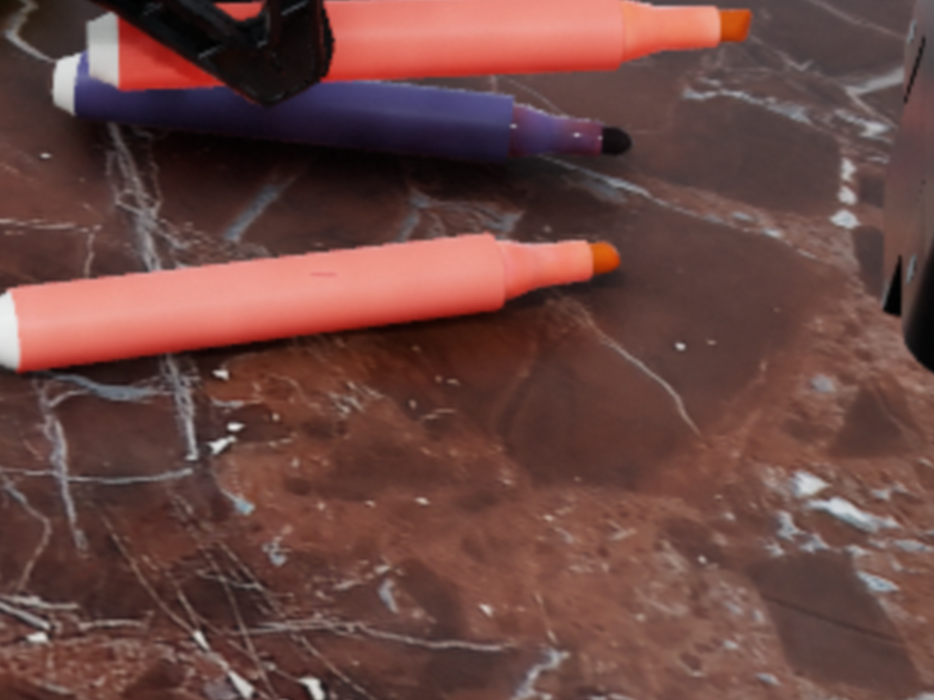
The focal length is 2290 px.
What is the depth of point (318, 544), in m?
0.382
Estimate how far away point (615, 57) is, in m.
0.423
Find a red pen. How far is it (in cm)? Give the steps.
Pixel: (410, 22)
Opposite edges: (335, 40), (749, 23)
Size in pixels = √((749 − 335)² + (40 − 23)²) = 414 px
Real size ≈ 7.9 cm
Distance from the camera = focal length × real size / size in pixels = 2290 × 7.9 / 414 = 43.7 cm
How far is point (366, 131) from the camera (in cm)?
48.4
